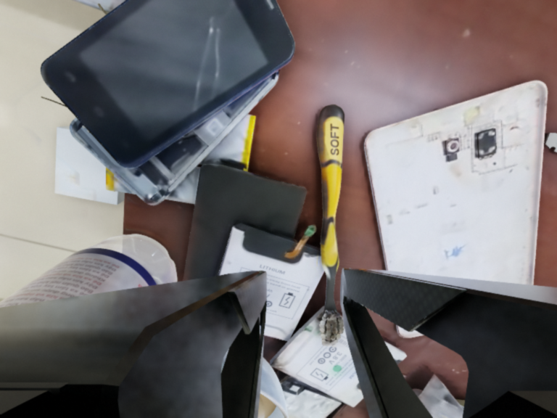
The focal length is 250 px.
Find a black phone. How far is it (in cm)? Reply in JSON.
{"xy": [187, 53], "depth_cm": 11.9}
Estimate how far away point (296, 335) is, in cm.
20.1
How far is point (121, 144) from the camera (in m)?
0.135
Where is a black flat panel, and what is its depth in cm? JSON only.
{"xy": [218, 199], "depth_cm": 16.5}
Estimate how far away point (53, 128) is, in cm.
28.0
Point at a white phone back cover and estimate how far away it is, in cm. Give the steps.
Location: (441, 202)
Edge pixels: (367, 170), (540, 183)
Span in the image = sqrt((540 - 367)^2 + (183 - 170)^2) = 173 px
Real span: about 11.5 cm
Distance from the camera = focal length * real span / span in the image = 250 * 11.5 / 173 = 16.6 cm
